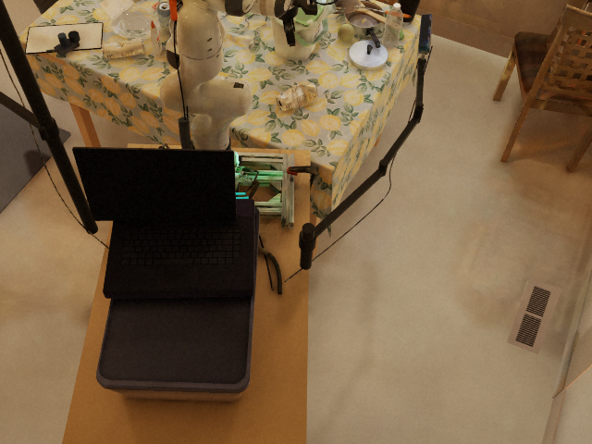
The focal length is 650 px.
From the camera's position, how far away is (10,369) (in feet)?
8.418

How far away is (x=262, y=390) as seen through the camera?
1.729 metres

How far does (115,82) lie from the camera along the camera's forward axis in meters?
2.423

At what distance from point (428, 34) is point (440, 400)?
1399mm

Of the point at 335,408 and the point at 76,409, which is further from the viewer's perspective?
the point at 335,408

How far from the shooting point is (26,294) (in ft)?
9.018

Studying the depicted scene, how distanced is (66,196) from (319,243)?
3.948ft

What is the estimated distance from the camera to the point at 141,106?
245.7 cm

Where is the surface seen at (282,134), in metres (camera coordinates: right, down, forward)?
(-0.047, -0.307, 2.286)

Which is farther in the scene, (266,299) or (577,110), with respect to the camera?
(577,110)

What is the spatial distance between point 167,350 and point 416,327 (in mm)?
1405

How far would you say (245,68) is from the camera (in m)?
2.462

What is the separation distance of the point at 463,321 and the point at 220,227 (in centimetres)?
141.6

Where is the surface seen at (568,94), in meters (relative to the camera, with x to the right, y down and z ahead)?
(1.206, -0.563, 2.878)

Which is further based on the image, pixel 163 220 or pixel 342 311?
pixel 342 311

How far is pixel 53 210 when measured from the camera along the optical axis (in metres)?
2.989

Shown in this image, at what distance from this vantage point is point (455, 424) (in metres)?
2.497
